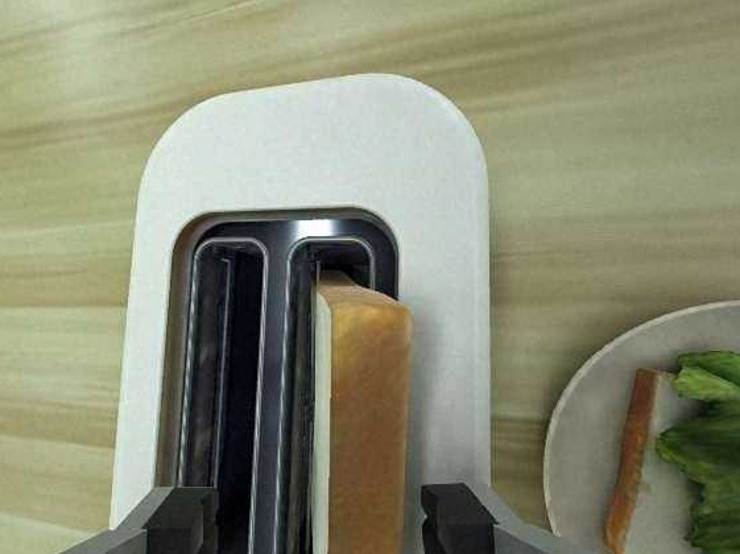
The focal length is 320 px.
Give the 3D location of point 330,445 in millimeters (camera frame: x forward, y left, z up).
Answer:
(71, 10, -37)

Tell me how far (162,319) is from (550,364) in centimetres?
24.4

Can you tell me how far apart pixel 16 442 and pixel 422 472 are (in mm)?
448

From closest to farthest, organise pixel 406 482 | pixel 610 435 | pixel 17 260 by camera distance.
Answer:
1. pixel 406 482
2. pixel 610 435
3. pixel 17 260

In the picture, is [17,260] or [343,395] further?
[17,260]

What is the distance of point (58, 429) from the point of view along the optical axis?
27.7cm

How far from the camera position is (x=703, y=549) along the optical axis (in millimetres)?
205

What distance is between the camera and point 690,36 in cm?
25.5

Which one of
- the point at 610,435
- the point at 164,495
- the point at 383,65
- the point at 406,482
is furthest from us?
the point at 383,65

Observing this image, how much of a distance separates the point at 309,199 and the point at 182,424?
10.1 centimetres

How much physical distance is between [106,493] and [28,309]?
0.21 metres

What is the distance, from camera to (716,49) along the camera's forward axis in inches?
9.95

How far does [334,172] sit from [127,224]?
298 mm

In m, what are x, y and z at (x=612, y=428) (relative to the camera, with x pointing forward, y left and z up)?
(0.236, -0.148, -0.096)

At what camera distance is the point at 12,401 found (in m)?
0.28

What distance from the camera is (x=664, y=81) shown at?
0.25 metres

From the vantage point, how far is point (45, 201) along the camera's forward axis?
29.8 centimetres

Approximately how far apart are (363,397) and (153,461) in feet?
0.31

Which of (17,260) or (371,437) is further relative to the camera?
(17,260)

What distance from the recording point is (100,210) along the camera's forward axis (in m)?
0.29

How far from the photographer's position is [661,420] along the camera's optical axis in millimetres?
217

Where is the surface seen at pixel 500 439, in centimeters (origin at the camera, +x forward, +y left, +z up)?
(24.5, -8.5, -11.4)

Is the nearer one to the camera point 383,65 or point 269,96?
point 269,96
